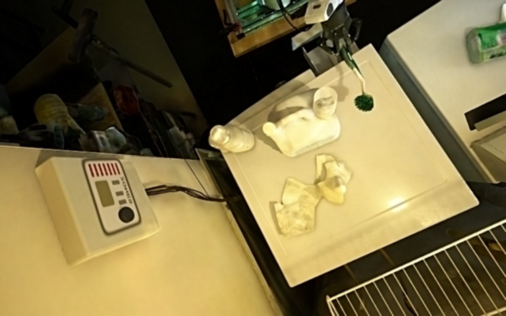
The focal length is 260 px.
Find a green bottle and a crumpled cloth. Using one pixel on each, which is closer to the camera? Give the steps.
Green bottle: pixel (481, 50), depth ≈ 86.7 cm
Crumpled cloth: pixel (293, 197), depth ≈ 96.7 cm
Comparison: 86.7 < 96.7
Answer: green bottle
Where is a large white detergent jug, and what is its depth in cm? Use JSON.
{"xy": [292, 118], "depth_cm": 73.4}
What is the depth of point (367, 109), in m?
0.777
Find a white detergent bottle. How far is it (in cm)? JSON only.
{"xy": [244, 139], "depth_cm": 93.0}
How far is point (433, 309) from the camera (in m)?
0.940
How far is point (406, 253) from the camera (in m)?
1.466
